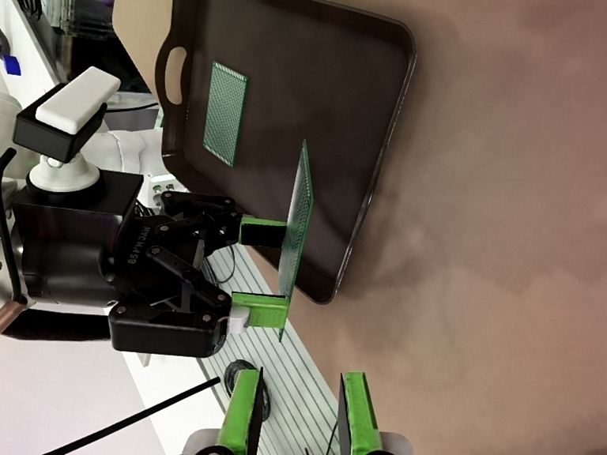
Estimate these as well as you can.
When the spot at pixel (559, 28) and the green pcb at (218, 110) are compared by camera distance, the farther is the green pcb at (218, 110).
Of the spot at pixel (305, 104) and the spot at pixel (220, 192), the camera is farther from the spot at pixel (220, 192).
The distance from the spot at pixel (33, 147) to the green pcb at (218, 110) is 38.4 centimeters.
